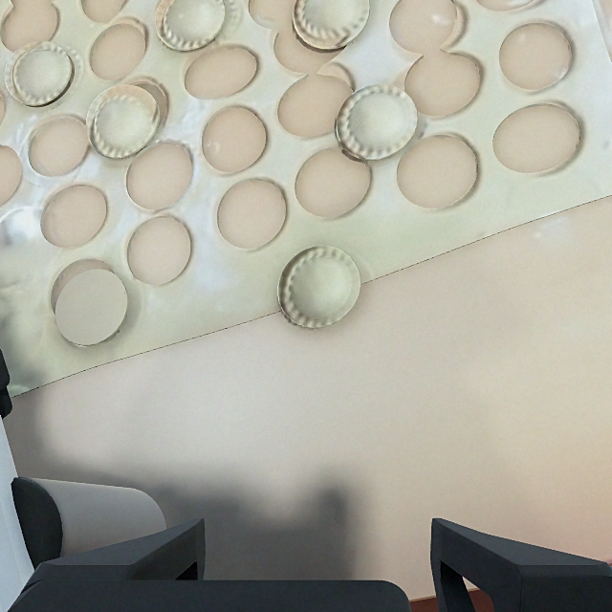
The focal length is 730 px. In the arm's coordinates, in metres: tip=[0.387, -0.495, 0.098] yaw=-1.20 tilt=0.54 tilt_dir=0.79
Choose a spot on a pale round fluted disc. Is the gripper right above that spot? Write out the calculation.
Pale round fluted disc: at (331, 278)
Spot straight below the gripper: (388, 529)
Error right in the picture ≈ -0.024 m
Error up in the picture ≈ 0.128 m
Picture right, in the arm's axes = (cos(yaw), sin(yaw)) = (cos(-1.20), sin(-1.20)) = (0.362, -0.932)
Picture up, in the arm's axes = (-sin(yaw), cos(yaw)) = (0.932, 0.362)
Move = error right × picture right + error up × picture up = -0.024 × (0.362, -0.932) + 0.128 × (0.932, 0.362) = (0.111, 0.069) m
New position = tip + move = (0.387, -0.495) + (0.111, 0.069) = (0.498, -0.426) m
Distance to move = √(0.111² + 0.069²) = 0.131 m
Lined up (within 0.02 m)? 0.131 ≥ 0.02, so no
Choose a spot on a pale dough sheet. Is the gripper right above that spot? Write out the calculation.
Pale dough sheet: at (31, 277)
Spot straight below the gripper: (388, 529)
Error right in the picture ≈ -0.214 m
Error up in the picture ≈ 0.148 m
Picture right, in the arm's axes = (cos(yaw), sin(yaw)) = (cos(-1.20), sin(-1.20)) = (0.362, -0.932)
Picture up, in the arm's axes = (-sin(yaw), cos(yaw)) = (0.932, 0.362)
Move = error right × picture right + error up × picture up = -0.214 × (0.362, -0.932) + 0.148 × (0.932, 0.362) = (0.060, 0.253) m
New position = tip + move = (0.387, -0.495) + (0.060, 0.253) = (0.447, -0.242) m
Distance to move = √(0.060² + 0.253²) = 0.260 m
Lined up (within 0.02 m)? 0.260 ≥ 0.02, so no
